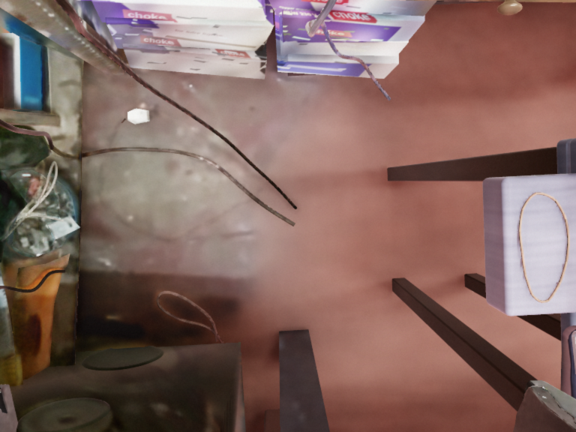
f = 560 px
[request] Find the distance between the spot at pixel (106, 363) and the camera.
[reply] 95.9 cm
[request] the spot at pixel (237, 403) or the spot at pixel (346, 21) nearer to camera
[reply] The spot at pixel (346, 21)
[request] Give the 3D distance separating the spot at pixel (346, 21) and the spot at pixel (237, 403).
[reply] 61.5 cm
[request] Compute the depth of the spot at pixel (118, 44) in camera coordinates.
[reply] 85.2 cm
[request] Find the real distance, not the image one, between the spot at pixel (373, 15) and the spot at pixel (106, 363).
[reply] 70.4 cm
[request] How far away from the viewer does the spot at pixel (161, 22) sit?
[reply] 73.5 cm
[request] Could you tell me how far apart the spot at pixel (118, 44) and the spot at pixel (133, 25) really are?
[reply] 11.6 cm
